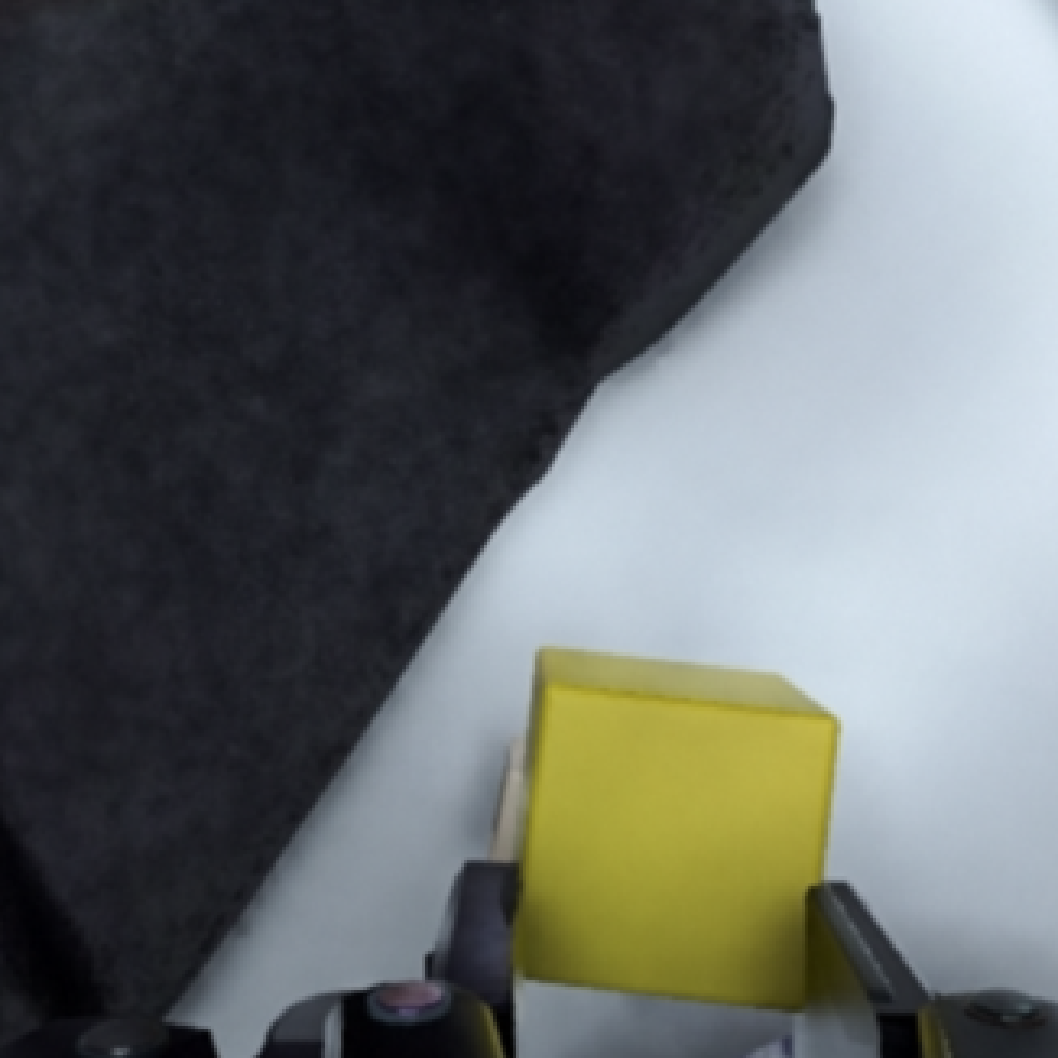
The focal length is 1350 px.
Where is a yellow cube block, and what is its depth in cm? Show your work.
Position in the image: (660, 822)
Edge pixels: (651, 996), (691, 662)
Size in the image = √((691 - 651)² + (996 - 662)²) = 336 px
Real size ≈ 3.5 cm
Depth = focal length × real size / size in the image = 1350 × 3.5 / 336 = 14.1 cm
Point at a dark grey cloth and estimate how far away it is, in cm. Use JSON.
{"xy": [300, 30], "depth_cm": 25.4}
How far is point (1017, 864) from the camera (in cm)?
26.3
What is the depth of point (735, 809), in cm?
13.2
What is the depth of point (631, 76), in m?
0.243
